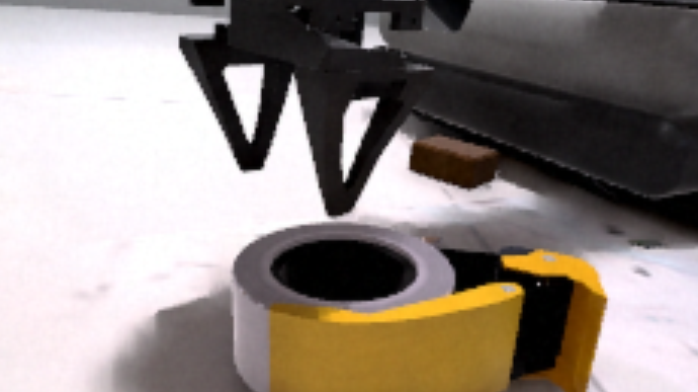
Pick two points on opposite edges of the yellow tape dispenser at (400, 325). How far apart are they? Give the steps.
Real span ≈ 17.2 cm
Endpoints: (233, 325), (600, 325)
Apparent span = 600 - 233 = 367 px
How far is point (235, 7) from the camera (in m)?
0.25
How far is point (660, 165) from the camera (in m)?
0.46
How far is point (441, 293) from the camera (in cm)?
26.0
